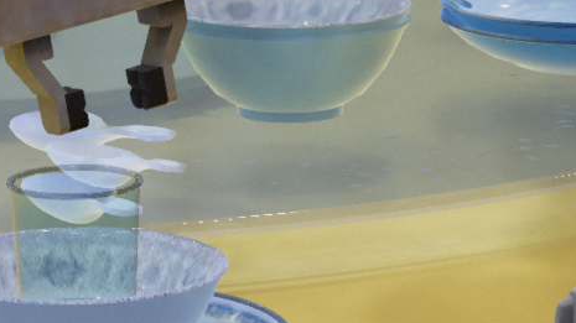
point (3,16) range from camera	1.54 meters
point (120,322) depth value	1.31 meters
sensor-to-point (231,26) distance	1.67 meters
point (182,280) camera distance	1.38 meters
viewer distance to point (296,111)	1.70 meters
